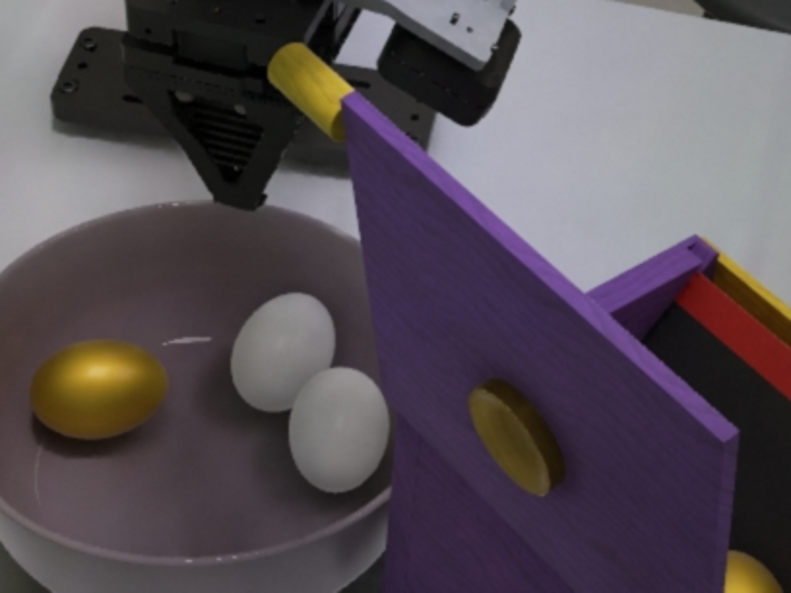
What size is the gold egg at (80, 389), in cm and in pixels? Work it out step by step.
Actual span ≈ 6.0 cm
Edges: (29, 389), (166, 389)
Span in pixels = 166 - 29 = 137 px
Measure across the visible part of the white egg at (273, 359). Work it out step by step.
Actual span ≈ 5.6 cm
Edges: (240, 394), (324, 306)
Span in pixels = sqrt((324 - 240)^2 + (394 - 306)^2) = 122 px
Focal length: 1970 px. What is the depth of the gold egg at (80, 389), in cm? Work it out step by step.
Depth = focal length * actual span / span in pixels = 1970 * 6.0 / 137 = 86.3 cm
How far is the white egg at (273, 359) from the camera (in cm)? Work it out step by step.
Depth = focal length * actual span / span in pixels = 1970 * 5.6 / 122 = 90.4 cm
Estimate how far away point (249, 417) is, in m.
0.899
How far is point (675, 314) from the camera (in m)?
0.789
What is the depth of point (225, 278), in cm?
92.4
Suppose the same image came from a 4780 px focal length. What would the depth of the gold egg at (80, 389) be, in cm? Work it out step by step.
Depth = focal length * actual span / span in pixels = 4780 * 6.0 / 137 = 209.3 cm
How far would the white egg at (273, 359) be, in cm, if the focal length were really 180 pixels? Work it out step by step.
Depth = focal length * actual span / span in pixels = 180 * 5.6 / 122 = 8.3 cm
